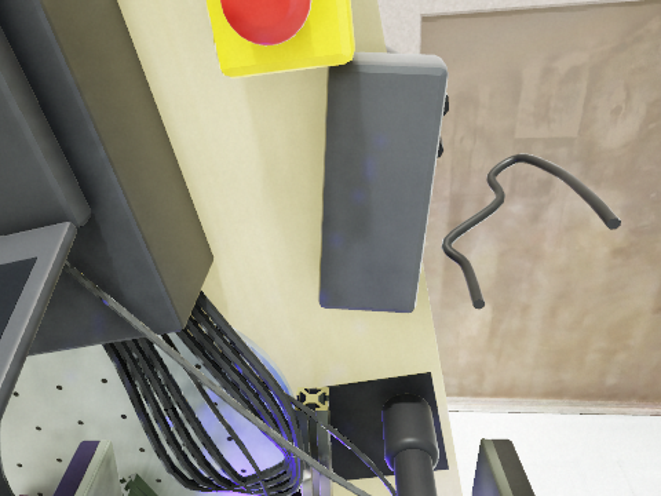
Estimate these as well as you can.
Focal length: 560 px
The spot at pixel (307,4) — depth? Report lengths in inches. About 9.0 inches from the camera.
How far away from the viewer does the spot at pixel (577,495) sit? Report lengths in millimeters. The depth is 1550 millimeters.
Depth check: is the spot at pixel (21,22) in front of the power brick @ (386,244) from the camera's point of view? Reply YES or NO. YES
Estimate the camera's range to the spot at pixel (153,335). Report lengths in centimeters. 30.0 centimeters or so.
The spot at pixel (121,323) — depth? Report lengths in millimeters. 318 millimeters, roughly.
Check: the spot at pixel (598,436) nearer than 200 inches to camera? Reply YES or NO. YES
